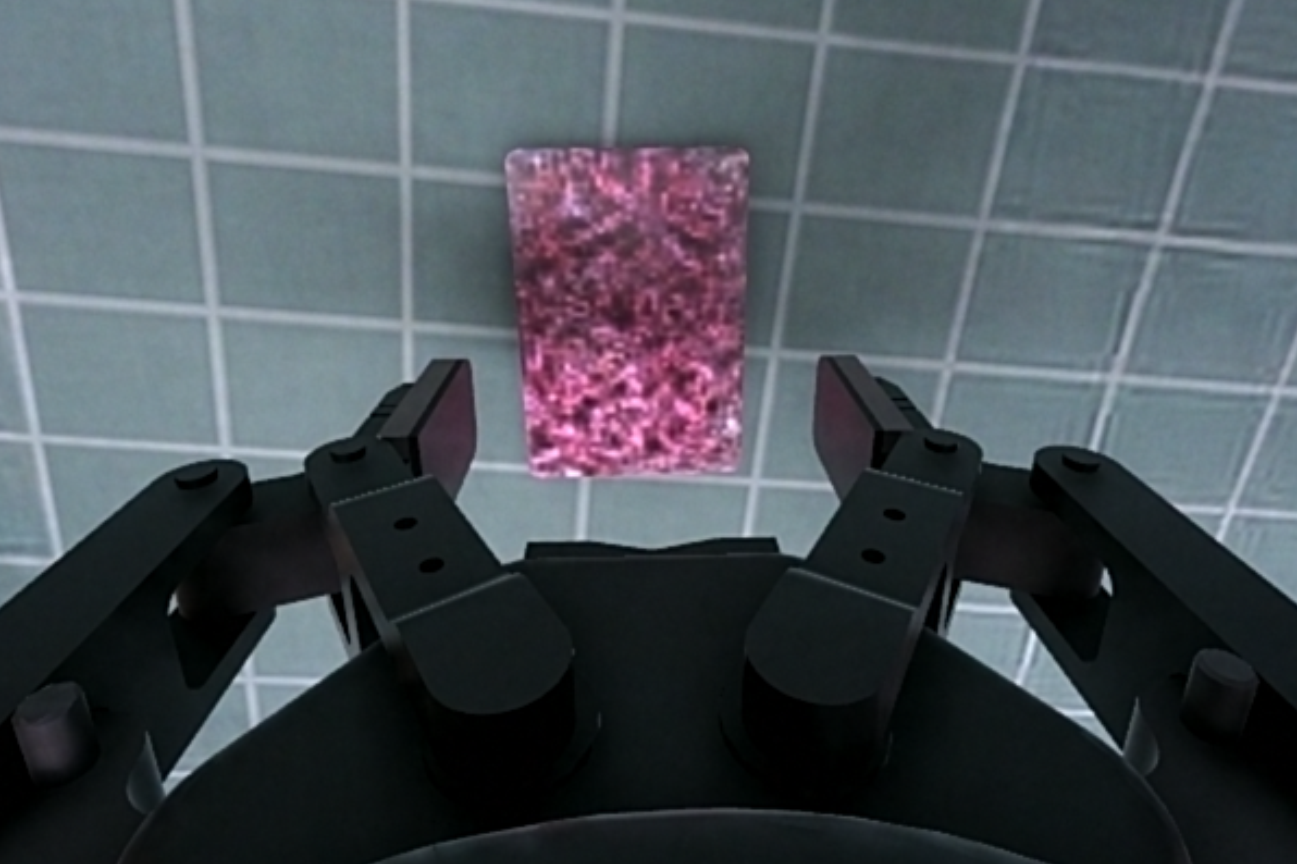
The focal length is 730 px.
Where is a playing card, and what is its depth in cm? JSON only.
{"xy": [673, 286], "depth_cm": 18.2}
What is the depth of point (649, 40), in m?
0.166
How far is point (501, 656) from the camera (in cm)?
6.0
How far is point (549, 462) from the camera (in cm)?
19.6
